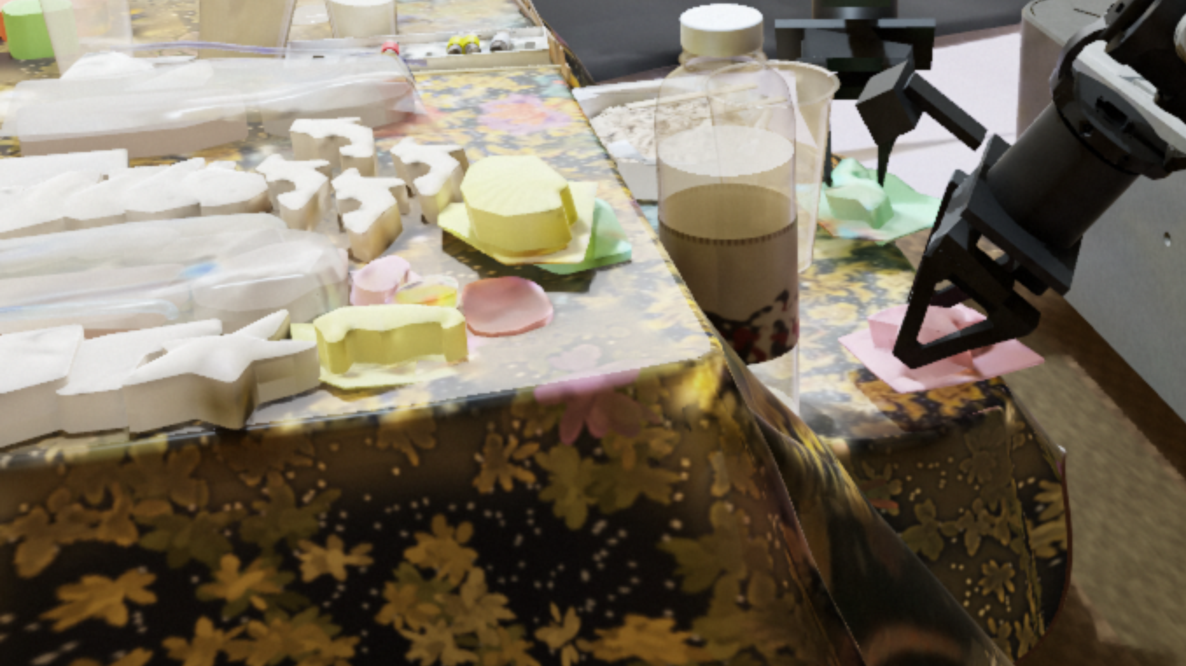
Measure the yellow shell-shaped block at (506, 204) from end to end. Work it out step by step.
Real span ≈ 6.7 cm
Edges: (461, 185), (589, 239)
Span in the image = √((589 − 461)² + (239 − 185)²) = 139 px
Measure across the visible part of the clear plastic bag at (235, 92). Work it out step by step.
Real span ≈ 22.2 cm
Edges: (7, 111), (414, 78)
Span in the image = √((414 − 7)² + (111 − 78)²) = 408 px
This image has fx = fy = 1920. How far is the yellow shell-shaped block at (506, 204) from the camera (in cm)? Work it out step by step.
Depth = focal length × real span ÷ span in the image = 1920 × 6.7 ÷ 139 = 92.5 cm
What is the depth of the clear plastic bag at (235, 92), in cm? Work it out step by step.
Depth = focal length × real span ÷ span in the image = 1920 × 22.2 ÷ 408 = 104.5 cm
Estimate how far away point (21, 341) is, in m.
0.796
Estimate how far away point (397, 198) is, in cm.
96.9
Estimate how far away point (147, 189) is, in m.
0.943
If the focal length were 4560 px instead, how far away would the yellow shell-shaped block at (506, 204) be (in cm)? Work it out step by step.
Depth = focal length × real span ÷ span in the image = 4560 × 6.7 ÷ 139 = 219.8 cm
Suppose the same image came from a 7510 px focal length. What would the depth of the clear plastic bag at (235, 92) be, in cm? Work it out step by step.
Depth = focal length × real span ÷ span in the image = 7510 × 22.2 ÷ 408 = 408.6 cm
